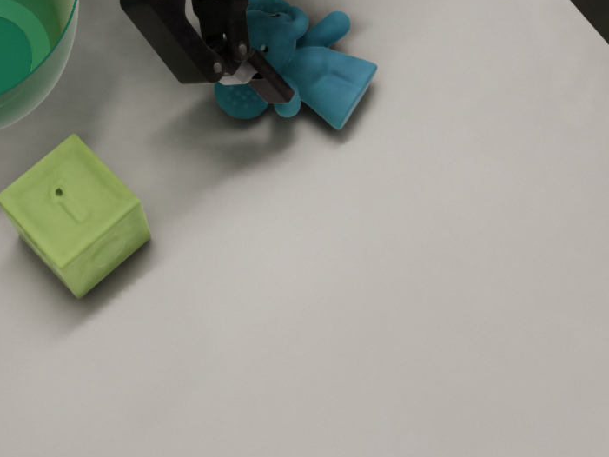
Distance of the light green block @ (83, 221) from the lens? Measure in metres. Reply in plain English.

The distance between the lens and the light green block @ (83, 221) is 0.54 m.

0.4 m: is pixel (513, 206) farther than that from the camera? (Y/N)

Y

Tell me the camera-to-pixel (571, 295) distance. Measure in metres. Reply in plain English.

The estimated depth of pixel (571, 295) from the camera is 0.59 m.

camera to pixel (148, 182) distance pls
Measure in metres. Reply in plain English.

Pixel (148, 182) lies at roughly 0.61 m from the camera.

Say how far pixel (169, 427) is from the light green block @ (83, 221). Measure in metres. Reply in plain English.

Pixel (169, 427) and the light green block @ (83, 221) are 0.12 m apart.

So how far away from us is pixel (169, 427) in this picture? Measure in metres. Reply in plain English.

Measured from the camera, pixel (169, 427) is 0.56 m away.

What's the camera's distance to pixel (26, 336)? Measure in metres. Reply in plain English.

The camera sees pixel (26, 336) at a depth of 0.57 m.

